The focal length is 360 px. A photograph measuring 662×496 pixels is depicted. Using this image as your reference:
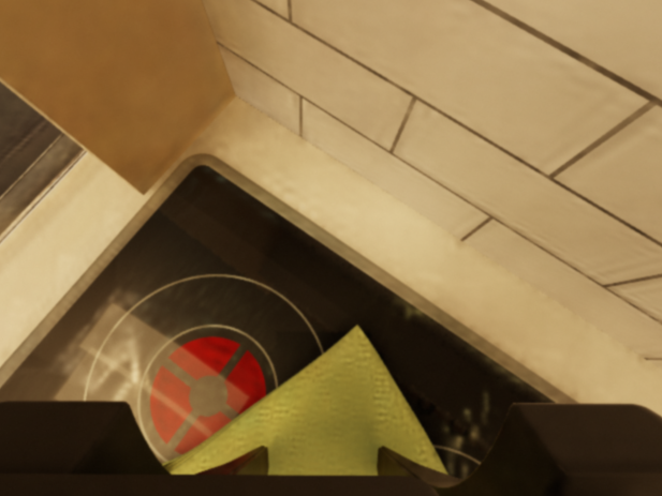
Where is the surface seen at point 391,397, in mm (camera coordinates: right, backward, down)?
(26, -156, 64)

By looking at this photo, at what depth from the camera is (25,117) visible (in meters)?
0.264

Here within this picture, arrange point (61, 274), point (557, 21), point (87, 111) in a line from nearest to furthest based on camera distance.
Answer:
point (557, 21) → point (87, 111) → point (61, 274)

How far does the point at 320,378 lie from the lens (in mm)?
157

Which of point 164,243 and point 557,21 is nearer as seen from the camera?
point 557,21

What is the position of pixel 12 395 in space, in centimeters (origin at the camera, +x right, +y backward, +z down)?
(-13.9, -15.7, 6.5)

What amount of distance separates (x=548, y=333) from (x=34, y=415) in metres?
0.192

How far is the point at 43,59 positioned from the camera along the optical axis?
109mm

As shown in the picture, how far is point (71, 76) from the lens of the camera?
119mm

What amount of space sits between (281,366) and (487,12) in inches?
5.74

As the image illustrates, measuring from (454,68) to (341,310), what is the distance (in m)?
0.109

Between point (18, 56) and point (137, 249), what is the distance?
9.1 centimetres

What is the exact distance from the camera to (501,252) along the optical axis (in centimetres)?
17.0

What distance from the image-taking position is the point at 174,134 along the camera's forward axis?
178 mm

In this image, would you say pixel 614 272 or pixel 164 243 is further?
pixel 164 243

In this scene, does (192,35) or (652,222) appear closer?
(652,222)

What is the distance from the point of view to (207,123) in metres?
0.195

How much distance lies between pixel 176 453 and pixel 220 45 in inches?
7.16

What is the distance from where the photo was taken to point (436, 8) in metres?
0.090

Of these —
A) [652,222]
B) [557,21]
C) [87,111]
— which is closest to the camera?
[557,21]

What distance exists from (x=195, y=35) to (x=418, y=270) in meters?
0.145

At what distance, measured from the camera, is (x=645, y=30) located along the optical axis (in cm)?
6.9

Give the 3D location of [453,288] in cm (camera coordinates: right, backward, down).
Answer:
(6.0, -17.8, 2.0)
